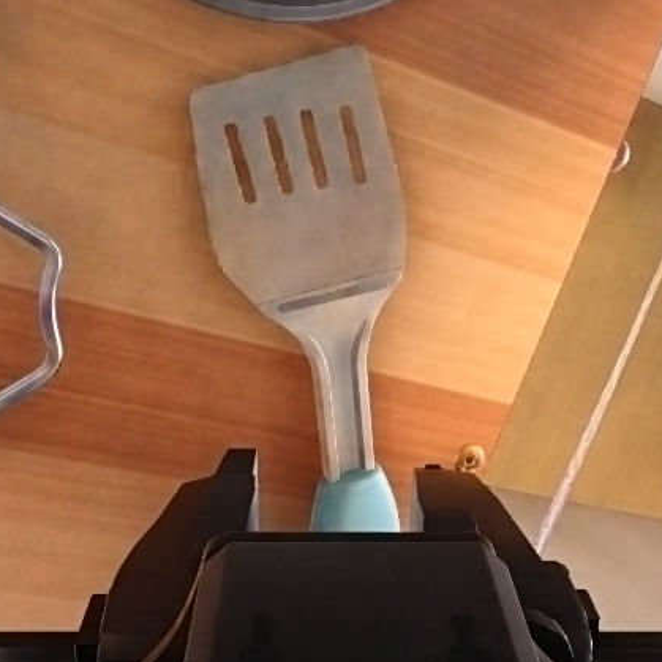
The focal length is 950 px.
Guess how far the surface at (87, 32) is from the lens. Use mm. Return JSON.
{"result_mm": 154}
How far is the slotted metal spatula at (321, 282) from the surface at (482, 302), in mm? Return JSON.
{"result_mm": 47}
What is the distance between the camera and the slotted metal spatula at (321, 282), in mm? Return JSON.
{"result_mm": 164}
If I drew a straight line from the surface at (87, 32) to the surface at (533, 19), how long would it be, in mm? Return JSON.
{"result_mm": 83}
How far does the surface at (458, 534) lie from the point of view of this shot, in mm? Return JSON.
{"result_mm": 94}
